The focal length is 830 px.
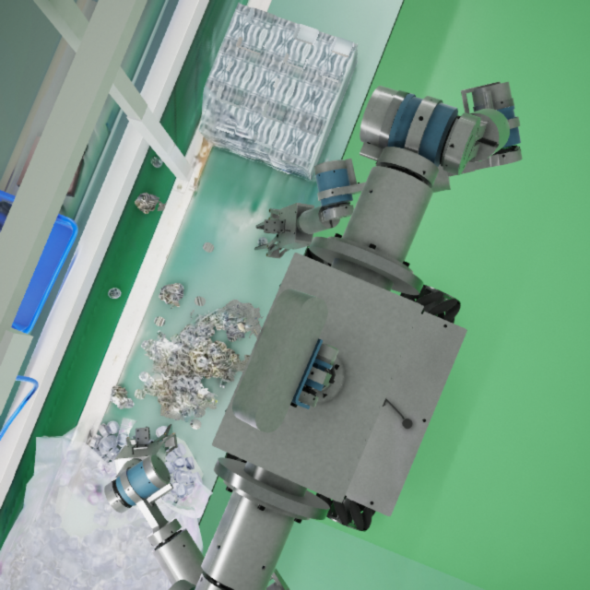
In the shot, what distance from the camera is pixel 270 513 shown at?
1092mm

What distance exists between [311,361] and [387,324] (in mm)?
187

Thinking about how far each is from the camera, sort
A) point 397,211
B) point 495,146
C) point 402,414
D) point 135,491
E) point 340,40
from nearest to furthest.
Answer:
point 397,211, point 495,146, point 135,491, point 340,40, point 402,414

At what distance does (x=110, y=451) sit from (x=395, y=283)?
38.03 inches

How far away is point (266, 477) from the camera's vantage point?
1.098 m

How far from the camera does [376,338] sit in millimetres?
1059

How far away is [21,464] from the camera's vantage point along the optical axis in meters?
1.889

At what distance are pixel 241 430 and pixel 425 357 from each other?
1302mm

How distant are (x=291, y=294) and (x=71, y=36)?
1.708 feet

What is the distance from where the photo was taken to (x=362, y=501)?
2256mm

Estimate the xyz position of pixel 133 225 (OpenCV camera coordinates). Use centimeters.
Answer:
(-37.5, -16.1, 193.3)

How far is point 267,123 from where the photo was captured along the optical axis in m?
1.826

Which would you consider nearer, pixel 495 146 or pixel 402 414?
pixel 495 146

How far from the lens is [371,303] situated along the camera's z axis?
3.492 feet

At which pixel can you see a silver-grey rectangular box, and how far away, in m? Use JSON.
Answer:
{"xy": [251, 96], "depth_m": 1.835}

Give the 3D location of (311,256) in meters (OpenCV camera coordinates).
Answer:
(0.049, -0.116, 2.535)

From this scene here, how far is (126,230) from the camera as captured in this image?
1.933m

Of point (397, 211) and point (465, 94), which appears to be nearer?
point (397, 211)
